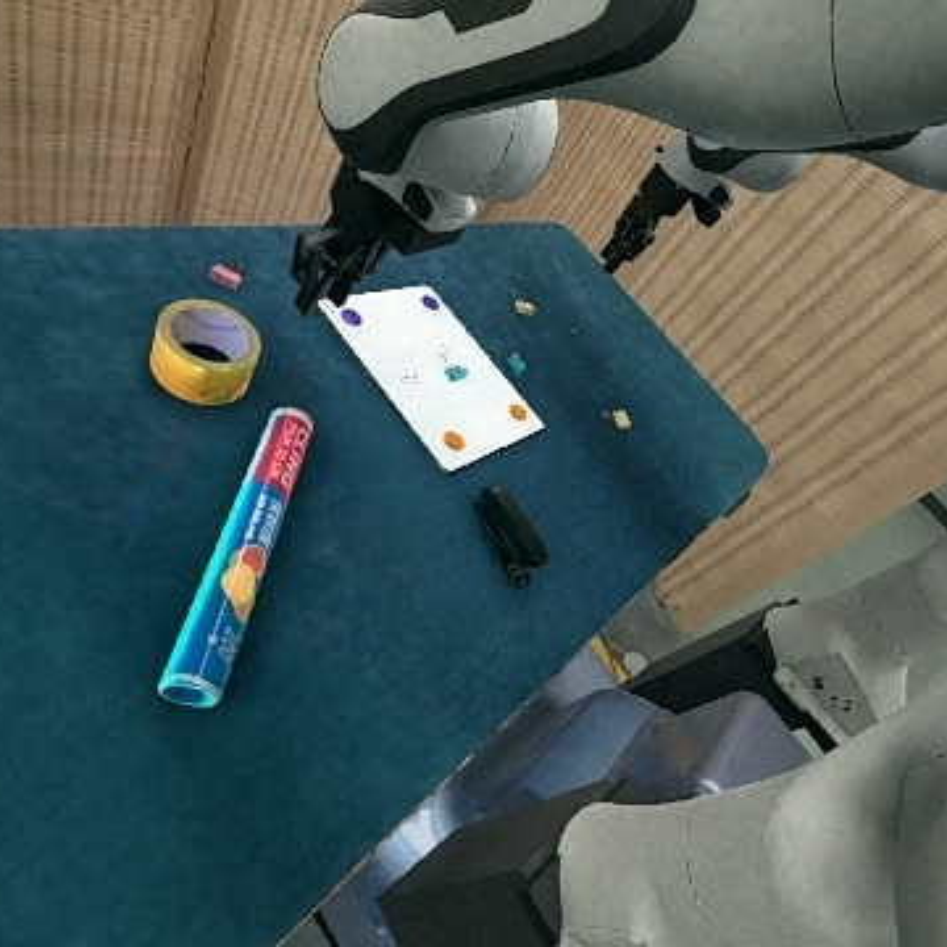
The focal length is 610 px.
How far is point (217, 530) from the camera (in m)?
0.568
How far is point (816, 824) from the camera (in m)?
0.388
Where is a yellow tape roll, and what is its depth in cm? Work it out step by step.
Position in the image: (201, 382)
Endpoints: (192, 402), (217, 302)
Span in the image = √((217 - 192)² + (402 - 302)²) = 103 px
Real span ≈ 11.2 cm
Distance from the camera = focal length · real span / span in the image = 610 · 11.2 / 103 = 66.3 cm
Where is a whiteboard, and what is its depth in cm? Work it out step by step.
Position in the image: (435, 398)
Endpoints: (373, 292), (496, 454)
Span in the image = √((496 - 373)² + (454 - 292)²) = 203 px
Real span ≈ 29.9 cm
Distance from the camera = focal length · real span / span in the image = 610 · 29.9 / 203 = 89.8 cm
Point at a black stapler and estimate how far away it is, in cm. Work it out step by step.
Position in the image: (506, 537)
Endpoints: (487, 486), (530, 570)
Span in the image = √((530 - 487)² + (570 - 486)²) = 94 px
Real span ≈ 11.0 cm
Distance from the camera = focal length · real span / span in the image = 610 · 11.0 / 94 = 71.4 cm
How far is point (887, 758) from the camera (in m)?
0.379
